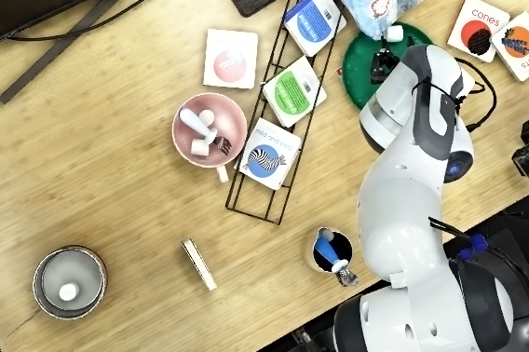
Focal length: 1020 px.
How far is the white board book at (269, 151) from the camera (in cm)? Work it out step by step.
Real size ≈ 9.9 cm
Opposite edges: (255, 179), (282, 128)
Size in the image = sqrt((282 - 255)^2 + (179 - 128)^2) = 58 px
Distance from the camera = focal length * real size / size in the image = 1020 * 9.9 / 58 = 174.1 cm
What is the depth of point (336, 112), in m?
1.82
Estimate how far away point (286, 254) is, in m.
1.78
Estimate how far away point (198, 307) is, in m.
1.75
